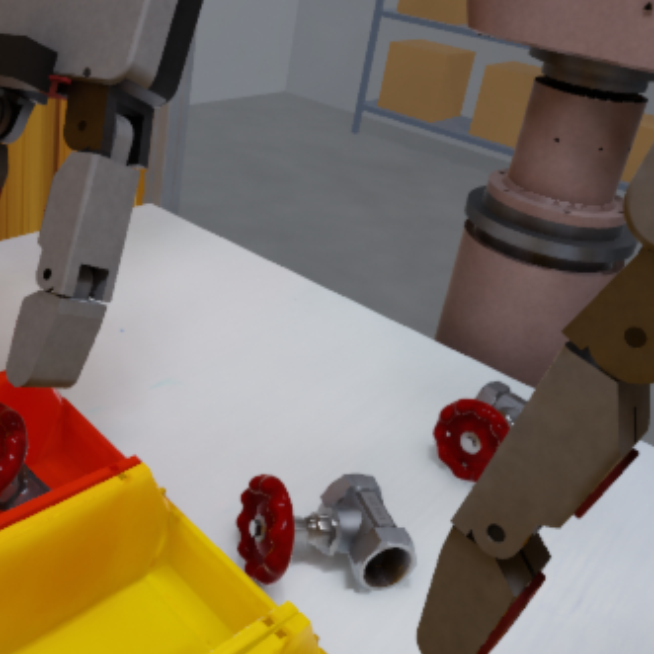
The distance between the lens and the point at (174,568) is 0.472 metres.
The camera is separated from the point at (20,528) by 0.374 metres.
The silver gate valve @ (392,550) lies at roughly 0.516 metres from the camera.
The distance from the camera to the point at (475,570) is 0.270 metres.
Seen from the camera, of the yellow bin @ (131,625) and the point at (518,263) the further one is the point at (518,263).
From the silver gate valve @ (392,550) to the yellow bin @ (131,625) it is 0.169 metres.
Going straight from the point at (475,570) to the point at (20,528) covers 0.222 metres.
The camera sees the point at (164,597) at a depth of 0.456 metres.
